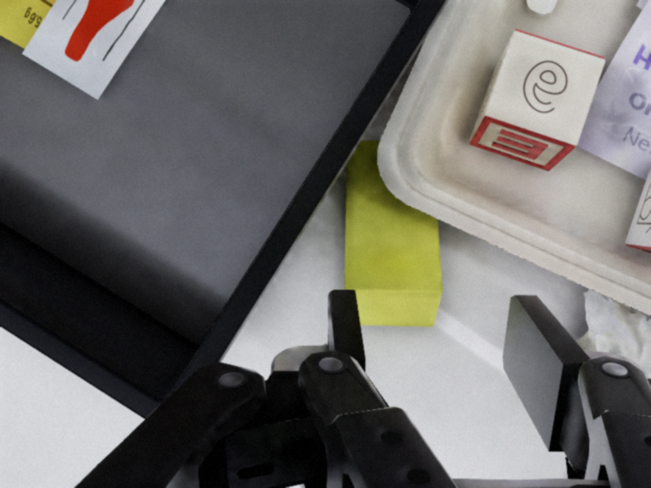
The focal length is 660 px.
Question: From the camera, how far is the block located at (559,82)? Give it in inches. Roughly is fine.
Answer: 8

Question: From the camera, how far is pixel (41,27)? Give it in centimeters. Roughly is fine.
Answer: 24

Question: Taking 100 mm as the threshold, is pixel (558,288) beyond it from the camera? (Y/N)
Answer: Y

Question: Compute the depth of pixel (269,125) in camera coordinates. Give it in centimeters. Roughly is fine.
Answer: 23

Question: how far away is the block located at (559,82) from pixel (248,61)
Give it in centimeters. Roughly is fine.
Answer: 11

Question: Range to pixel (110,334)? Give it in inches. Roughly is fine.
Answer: 8

